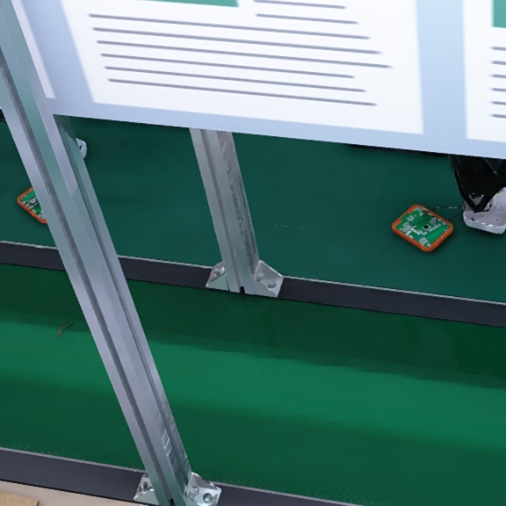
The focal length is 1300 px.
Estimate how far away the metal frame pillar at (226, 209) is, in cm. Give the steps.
Physical span ≈ 5.5 cm
Edges: (210, 213), (247, 204)
Apparent span = sqrt((247 - 210)^2 + (213 - 204)^2) = 38 px
Depth = focal length * physical span / apparent span = 1300 * 5.5 / 38 = 188.2 cm
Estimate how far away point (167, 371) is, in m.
1.833
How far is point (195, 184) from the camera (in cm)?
205.6
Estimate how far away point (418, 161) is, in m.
2.042
